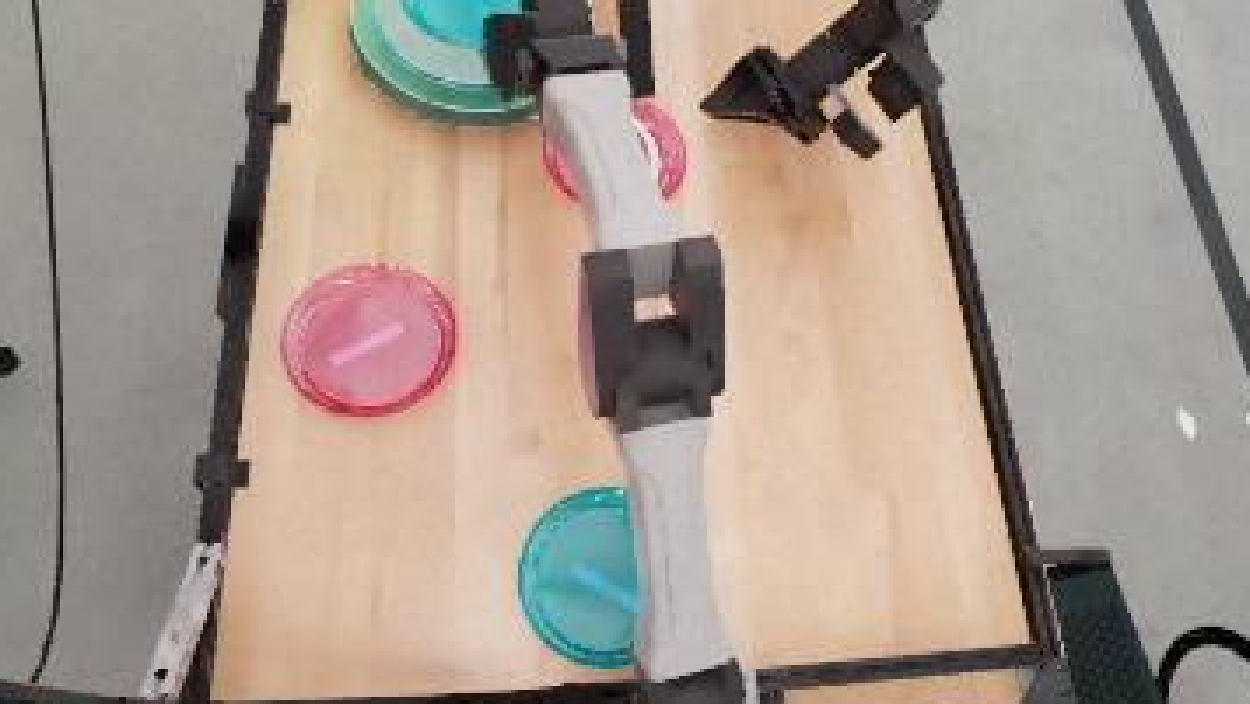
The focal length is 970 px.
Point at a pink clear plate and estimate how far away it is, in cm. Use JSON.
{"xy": [344, 352], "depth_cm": 90.9}
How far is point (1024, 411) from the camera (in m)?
1.979
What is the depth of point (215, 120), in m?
1.904
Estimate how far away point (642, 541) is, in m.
0.685
